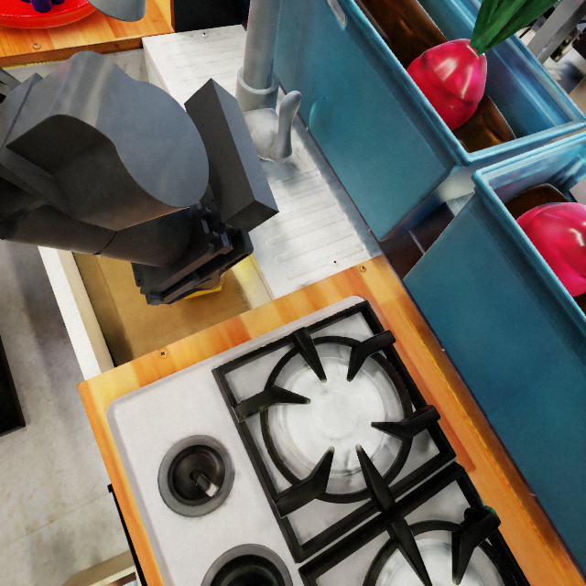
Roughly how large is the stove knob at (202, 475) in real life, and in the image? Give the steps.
Real span ≈ 3.6 cm
Edges: (167, 475), (225, 475)
Span in pixels = 225 − 167 = 58 px
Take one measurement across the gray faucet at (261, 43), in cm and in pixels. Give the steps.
Real span ≈ 2.2 cm
Edges: (245, 42), (275, 45)
Span in pixels = √((275 − 245)² + (45 − 42)²) = 30 px
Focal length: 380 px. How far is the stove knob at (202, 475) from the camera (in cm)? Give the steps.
Depth = focal length × real span ÷ span in pixels = 380 × 3.6 ÷ 58 = 23.6 cm
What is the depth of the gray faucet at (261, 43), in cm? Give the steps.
Depth = focal length × real span ÷ span in pixels = 380 × 2.2 ÷ 30 = 27.9 cm
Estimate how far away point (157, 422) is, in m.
0.258
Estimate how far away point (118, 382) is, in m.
0.274
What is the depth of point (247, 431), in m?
0.255
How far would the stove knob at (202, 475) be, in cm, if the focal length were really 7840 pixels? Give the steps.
Depth = focal length × real span ÷ span in pixels = 7840 × 3.6 ÷ 58 = 486.6 cm
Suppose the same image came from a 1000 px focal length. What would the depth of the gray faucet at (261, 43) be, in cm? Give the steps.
Depth = focal length × real span ÷ span in pixels = 1000 × 2.2 ÷ 30 = 73.3 cm
